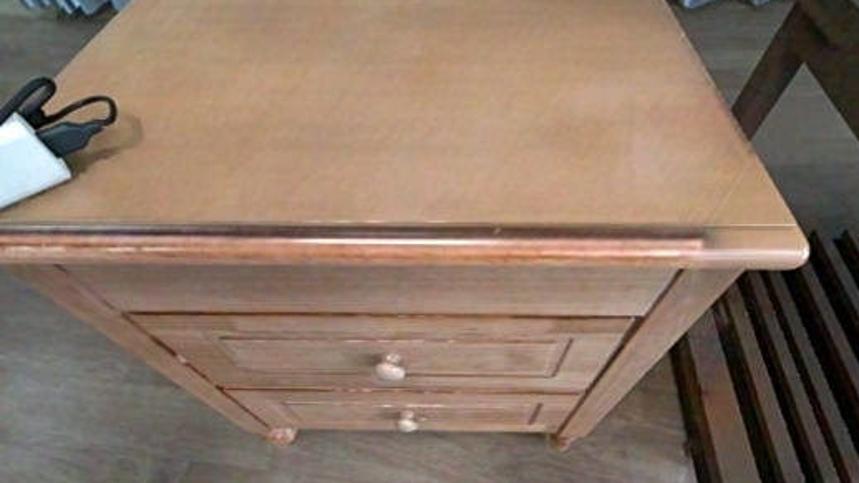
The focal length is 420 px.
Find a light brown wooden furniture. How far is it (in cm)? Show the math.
Pixel: (319, 341)
Edges: (172, 348), (609, 352)
Span in pixels = √((609 - 172)² + (352 - 348)²) = 437 px
True span ≈ 38.4 cm
Depth = focal length · true span / span in pixels = 420 · 38.4 / 437 = 36.9 cm
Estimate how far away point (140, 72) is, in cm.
32.1
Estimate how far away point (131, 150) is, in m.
0.269
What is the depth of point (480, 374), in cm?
41.3
